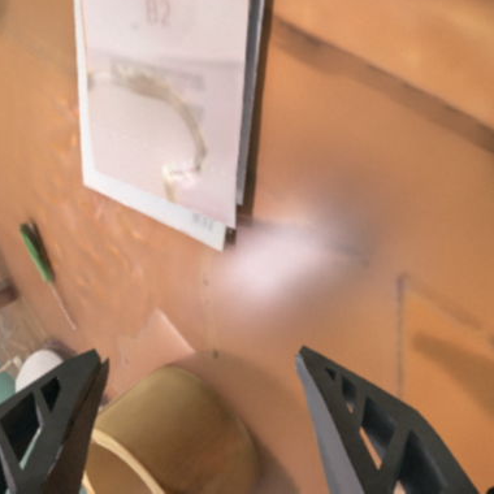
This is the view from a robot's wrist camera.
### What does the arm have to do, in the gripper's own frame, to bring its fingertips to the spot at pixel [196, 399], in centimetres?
Left: 0.3 cm; down: 11.8 cm; forward: 10.7 cm.

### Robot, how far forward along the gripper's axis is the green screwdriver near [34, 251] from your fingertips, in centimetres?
21.3 cm.

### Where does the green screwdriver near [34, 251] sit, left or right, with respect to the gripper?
Left.

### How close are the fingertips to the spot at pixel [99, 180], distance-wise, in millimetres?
171 mm.

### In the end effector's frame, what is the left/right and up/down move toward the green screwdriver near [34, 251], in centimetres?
Left: 11.9 cm; down: 8.0 cm.

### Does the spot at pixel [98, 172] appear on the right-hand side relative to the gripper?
No.

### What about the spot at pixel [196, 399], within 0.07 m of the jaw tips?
No.

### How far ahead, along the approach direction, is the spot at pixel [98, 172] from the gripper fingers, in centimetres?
16.1 cm.

